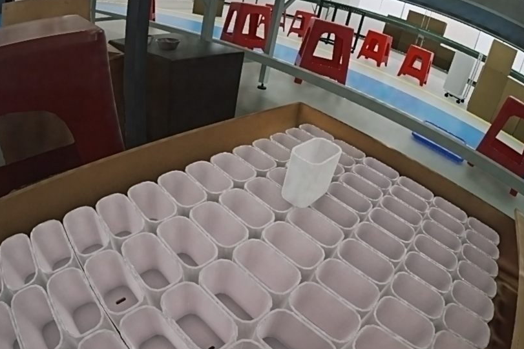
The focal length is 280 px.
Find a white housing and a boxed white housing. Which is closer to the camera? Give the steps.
White housing: pixel (312, 171), depth ≈ 20.4 cm
Boxed white housing: pixel (271, 333), depth ≈ 16.1 cm
Compare the depths: 16.1 < 20.4
Answer: boxed white housing
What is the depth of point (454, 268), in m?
0.194
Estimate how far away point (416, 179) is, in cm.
30.4
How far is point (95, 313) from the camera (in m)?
0.140
